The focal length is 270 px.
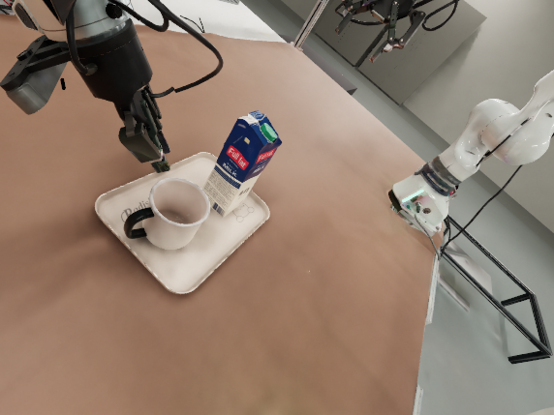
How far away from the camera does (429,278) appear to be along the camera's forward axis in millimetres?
865

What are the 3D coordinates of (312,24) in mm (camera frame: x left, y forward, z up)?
(-196, 1618, 1073)

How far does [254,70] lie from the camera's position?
3.716 feet

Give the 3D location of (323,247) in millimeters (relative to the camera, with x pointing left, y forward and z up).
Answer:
(-111, 682, -98)

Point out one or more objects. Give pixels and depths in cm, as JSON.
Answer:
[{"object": "white cup", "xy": [173, 197], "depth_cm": 46.2}]

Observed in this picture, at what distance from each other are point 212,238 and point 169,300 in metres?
0.143

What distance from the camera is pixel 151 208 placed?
0.384m

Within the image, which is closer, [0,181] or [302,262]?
[0,181]

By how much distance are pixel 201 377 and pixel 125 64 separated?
40.1cm

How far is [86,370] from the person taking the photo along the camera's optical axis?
0.301 m

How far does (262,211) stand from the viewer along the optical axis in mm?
633

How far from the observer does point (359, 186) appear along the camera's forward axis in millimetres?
993

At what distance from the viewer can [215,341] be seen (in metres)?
0.404

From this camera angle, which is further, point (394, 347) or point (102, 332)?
point (394, 347)

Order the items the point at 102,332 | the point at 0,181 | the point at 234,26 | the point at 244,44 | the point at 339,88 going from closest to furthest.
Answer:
the point at 102,332
the point at 0,181
the point at 244,44
the point at 234,26
the point at 339,88

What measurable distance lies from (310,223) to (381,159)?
730 millimetres

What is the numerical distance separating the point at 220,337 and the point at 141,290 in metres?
0.140

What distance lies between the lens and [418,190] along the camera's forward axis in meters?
0.974
